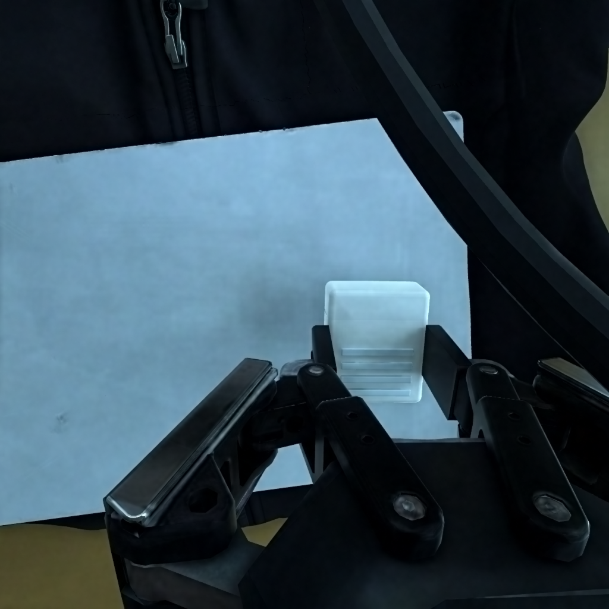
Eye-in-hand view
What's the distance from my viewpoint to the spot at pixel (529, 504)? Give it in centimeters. Approximately 7.1 cm.
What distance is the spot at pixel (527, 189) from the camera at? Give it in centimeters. The depth is 20.0 cm.
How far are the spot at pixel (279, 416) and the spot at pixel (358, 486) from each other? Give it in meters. 0.045 m
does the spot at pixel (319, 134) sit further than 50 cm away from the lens No
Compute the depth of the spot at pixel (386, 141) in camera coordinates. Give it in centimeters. Estimated at 20.0 cm.
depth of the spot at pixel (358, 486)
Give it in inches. Estimated at 3.1 in.
